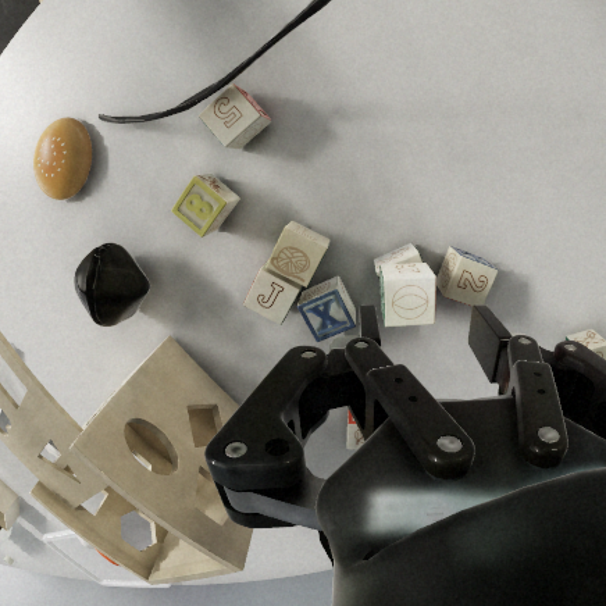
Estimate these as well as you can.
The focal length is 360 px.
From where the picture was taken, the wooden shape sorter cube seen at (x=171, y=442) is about 23cm away.
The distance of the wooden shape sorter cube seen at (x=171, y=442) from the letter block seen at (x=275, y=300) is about 12cm.
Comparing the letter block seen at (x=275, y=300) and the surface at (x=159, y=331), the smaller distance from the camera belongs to the letter block seen at (x=275, y=300).
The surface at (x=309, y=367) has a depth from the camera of 11cm.
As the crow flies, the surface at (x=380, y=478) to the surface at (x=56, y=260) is 34cm.
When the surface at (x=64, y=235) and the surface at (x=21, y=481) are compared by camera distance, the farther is the surface at (x=21, y=481).
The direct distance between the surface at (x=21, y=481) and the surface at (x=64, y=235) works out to 56cm.
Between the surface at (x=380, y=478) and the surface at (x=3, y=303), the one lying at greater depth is the surface at (x=3, y=303).
